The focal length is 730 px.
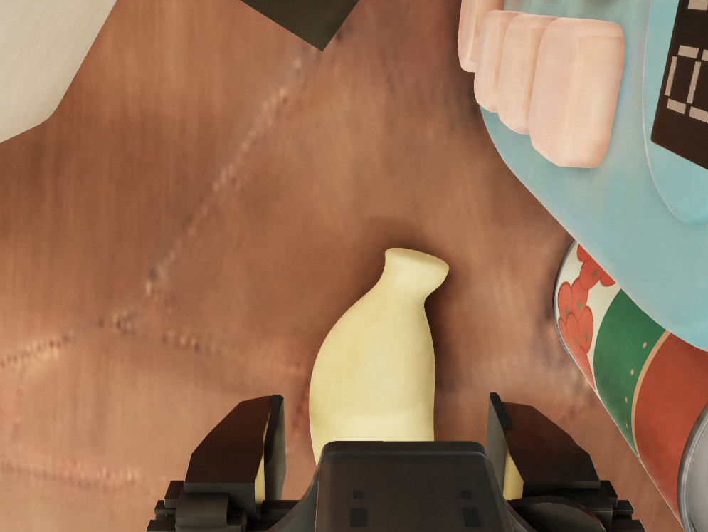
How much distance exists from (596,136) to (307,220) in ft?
0.38

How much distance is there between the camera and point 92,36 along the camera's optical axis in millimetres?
175

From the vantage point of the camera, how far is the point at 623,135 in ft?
0.28

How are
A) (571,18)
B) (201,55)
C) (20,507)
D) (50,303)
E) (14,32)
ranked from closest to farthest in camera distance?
(571,18) → (14,32) → (201,55) → (50,303) → (20,507)

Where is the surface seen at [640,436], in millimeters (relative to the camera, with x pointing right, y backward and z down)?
(59, -150, 35)

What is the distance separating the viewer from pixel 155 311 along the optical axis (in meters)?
0.20

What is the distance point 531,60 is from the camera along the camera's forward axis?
109mm

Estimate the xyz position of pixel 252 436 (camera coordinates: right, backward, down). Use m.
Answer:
(-0.022, -0.162, 0.038)

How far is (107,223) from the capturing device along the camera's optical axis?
0.20m

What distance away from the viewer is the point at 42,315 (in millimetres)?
205

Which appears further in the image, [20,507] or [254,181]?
[20,507]

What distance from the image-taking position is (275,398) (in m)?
0.18

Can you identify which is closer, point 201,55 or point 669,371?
point 669,371

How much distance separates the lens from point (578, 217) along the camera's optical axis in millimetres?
100

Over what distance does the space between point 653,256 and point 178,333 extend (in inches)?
6.14

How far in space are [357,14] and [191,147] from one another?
0.177ft

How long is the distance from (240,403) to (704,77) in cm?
14.1

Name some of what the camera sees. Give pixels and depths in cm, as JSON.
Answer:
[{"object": "yellow toy banana", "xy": [355, 400], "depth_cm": 18.5}]
